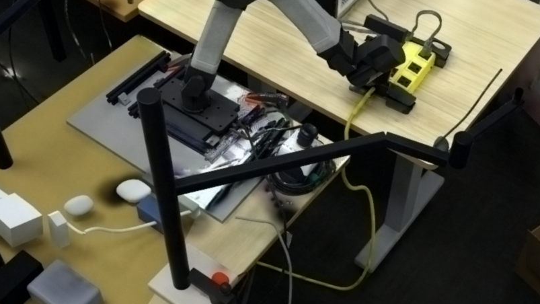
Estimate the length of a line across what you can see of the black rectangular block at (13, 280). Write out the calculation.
Actual size ≈ 8.0 cm
Edge pixels: (1, 267), (29, 298)
Size in the image = √((29 - 1)² + (298 - 267)²) = 42 px
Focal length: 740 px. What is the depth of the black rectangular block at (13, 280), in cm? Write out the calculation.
Distance from the camera = focal length × actual size / size in the image = 740 × 8.0 / 42 = 141.0 cm
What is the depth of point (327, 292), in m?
2.38
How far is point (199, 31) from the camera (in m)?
1.92
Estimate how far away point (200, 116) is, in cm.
166.1
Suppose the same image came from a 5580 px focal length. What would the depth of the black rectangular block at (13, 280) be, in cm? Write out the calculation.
Distance from the camera = focal length × actual size / size in the image = 5580 × 8.0 / 42 = 1062.9 cm
